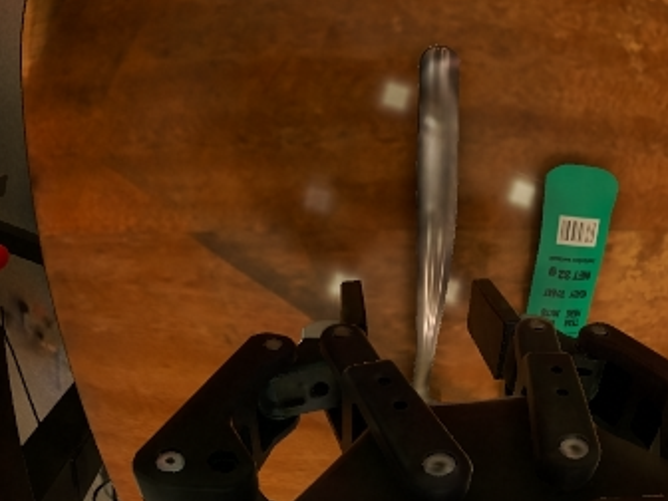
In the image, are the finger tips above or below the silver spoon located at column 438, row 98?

below

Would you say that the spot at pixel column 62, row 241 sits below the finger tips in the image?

no

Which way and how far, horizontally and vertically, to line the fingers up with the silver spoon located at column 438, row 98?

right 0.6 centimeters, up 7.5 centimeters

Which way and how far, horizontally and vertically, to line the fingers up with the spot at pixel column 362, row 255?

left 1.9 centimeters, up 1.4 centimeters

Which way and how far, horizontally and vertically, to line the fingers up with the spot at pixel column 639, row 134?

right 9.5 centimeters, up 6.8 centimeters

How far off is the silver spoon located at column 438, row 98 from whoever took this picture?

15.3 centimeters

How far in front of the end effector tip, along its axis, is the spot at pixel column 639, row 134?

0.7 centimeters

